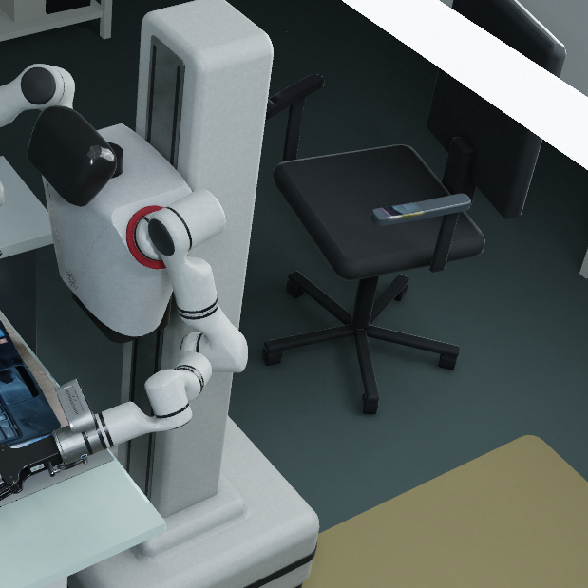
Q1. Compared to the spot at (228, 391), how much farther from the lens is the black office chair seen at (381, 191), in meters? Leave out the unit.
A1. 0.86

Q2. Next, the distance between the black office chair seen at (381, 191) and the spot at (309, 86). Use meters. Leave out the unit.
A2. 0.34

Q3. Measure how far the spot at (103, 317) and the spot at (115, 320) are from each other. Use meters. Leave out the unit.
A3. 0.03

Q4. If you stretched a string from the spot at (228, 391) straight to the spot at (173, 51), how long would it be, in meters? Leave out the unit.
A4. 0.81

Q5. From where this photo was taken, how far away is the spot at (209, 50), in meters? Leave out the unit.
A5. 2.30

Q6. Which is nearer in depth, the spot at (173, 51) or the spot at (309, 86)?
A6. spot at (173, 51)

Q7. How far is the spot at (167, 379) from the spot at (209, 50), in meters? Leave out the unit.
A7. 0.55

Q8. I'd like the distance from the camera to the spot at (103, 317). Use meters. Leave out the unit.
A8. 2.52

